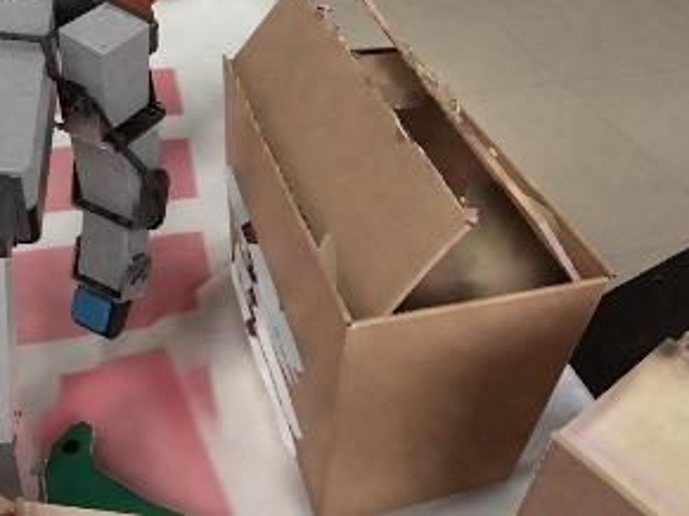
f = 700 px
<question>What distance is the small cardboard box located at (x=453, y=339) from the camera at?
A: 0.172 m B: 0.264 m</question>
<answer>B: 0.264 m</answer>
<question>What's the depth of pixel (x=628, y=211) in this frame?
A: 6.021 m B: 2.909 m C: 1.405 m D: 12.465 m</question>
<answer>C: 1.405 m</answer>
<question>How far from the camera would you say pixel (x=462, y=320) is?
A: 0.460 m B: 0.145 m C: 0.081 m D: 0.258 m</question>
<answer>D: 0.258 m</answer>
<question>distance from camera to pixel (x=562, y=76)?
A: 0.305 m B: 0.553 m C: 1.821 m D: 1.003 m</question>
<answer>C: 1.821 m</answer>
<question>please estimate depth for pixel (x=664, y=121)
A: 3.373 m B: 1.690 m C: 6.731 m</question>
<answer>B: 1.690 m</answer>
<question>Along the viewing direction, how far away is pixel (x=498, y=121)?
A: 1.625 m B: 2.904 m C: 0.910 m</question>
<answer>A: 1.625 m</answer>
